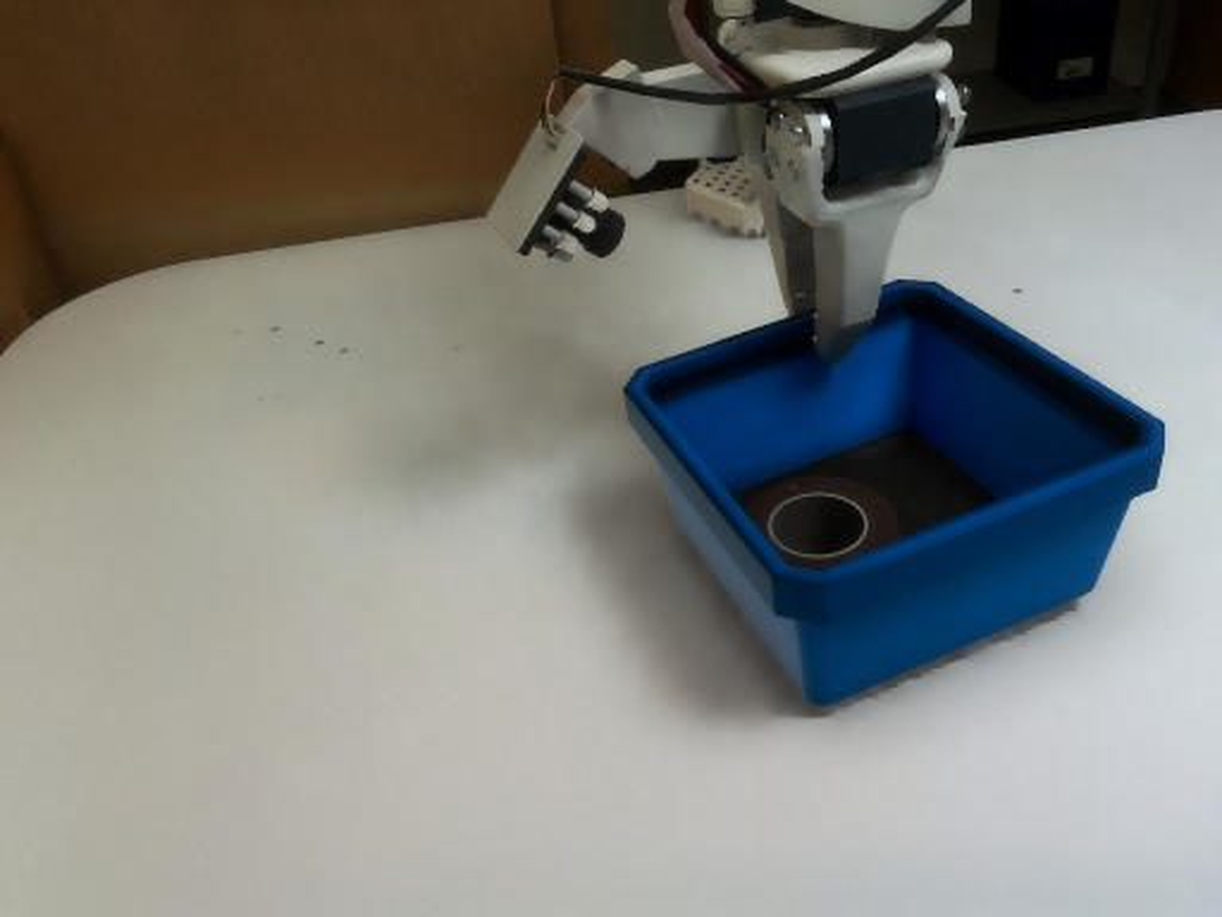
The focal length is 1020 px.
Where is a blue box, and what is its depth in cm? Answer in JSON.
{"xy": [977, 459], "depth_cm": 32.7}
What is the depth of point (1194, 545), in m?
0.31
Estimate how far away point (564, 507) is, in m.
0.36
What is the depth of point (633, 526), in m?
0.35
